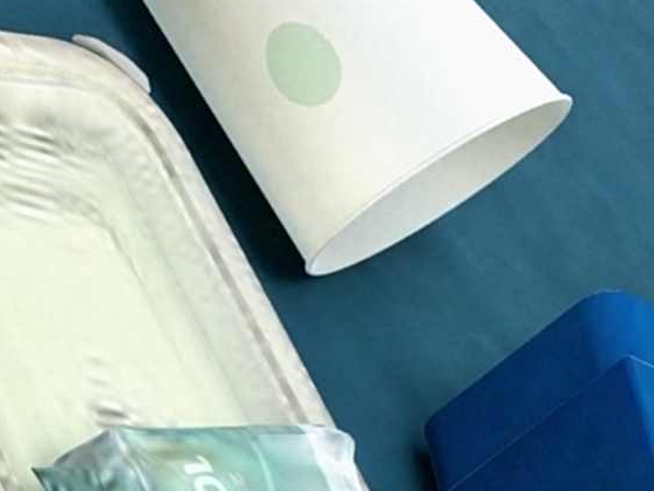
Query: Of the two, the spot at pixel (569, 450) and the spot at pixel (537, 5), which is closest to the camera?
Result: The spot at pixel (569, 450)
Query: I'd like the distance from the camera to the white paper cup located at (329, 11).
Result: 1013 millimeters
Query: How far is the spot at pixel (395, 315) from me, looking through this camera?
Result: 1055 millimeters
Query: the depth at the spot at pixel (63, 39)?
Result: 1022 millimeters
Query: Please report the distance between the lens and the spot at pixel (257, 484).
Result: 926 millimeters
